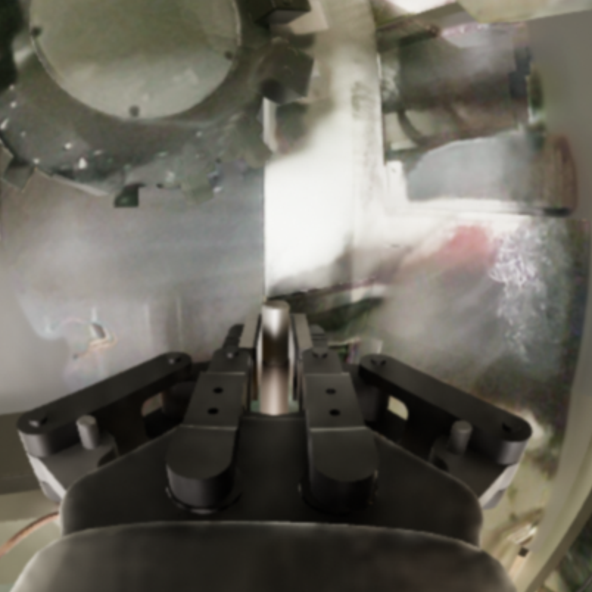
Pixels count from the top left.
[request] How far away from the viewer does point x=348, y=365 sit? In centimetres, please.
[reply] 12.2 cm
[request] When you look at this photo, can you tell me which of the two, point x=283, y=550 or point x=146, y=439, is positioned farther away from the camera that took it?
[reply] point x=146, y=439
[request] Where along the depth axis is point x=315, y=329, counting from the camera? In centimetres, please.
[reply] 15.2 cm
[request] Point x=130, y=448: less than 5 cm from camera?
[reply] no
[request] What's the camera's distance to point x=442, y=408? In centimetres, please.
[reply] 8.8 cm
[request] If I drew a straight line from point x=442, y=408 to point x=130, y=448, how long would it be? In centimetres, please.
[reply] 8.6 cm
[request] Tell me how far it is between point x=348, y=365 and point x=315, y=329. In centimetres, please.
[reply] 3.3 cm
[request] Let me know the depth of point x=80, y=401. In centimetres, please.
[reply] 8.2 cm
